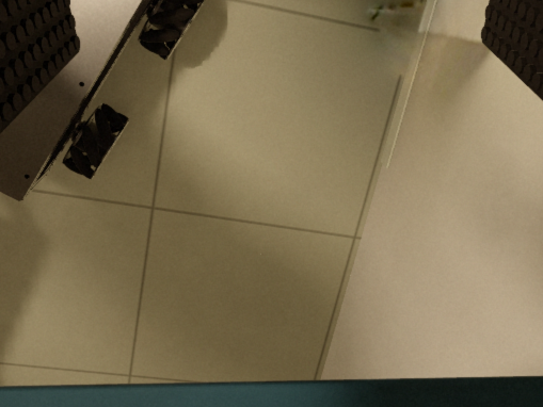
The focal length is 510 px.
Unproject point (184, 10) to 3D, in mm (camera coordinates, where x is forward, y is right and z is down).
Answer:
(1055, -187, -415)

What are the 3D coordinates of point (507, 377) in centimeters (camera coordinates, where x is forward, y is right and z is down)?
(2.2, 1.0, 0.7)

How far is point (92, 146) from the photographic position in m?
1.159

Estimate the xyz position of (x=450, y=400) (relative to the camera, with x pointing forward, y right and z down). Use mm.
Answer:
(21, 7, 8)

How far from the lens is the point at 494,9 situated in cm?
10.6

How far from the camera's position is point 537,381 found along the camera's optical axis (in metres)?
0.021

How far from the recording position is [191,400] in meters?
0.021

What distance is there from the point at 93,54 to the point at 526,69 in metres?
0.978

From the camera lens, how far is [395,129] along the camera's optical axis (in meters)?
1.352

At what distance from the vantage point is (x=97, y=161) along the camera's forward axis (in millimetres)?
1175

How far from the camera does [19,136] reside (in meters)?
1.008

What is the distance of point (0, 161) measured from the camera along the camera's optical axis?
3.368 ft

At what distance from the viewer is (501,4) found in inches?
4.06
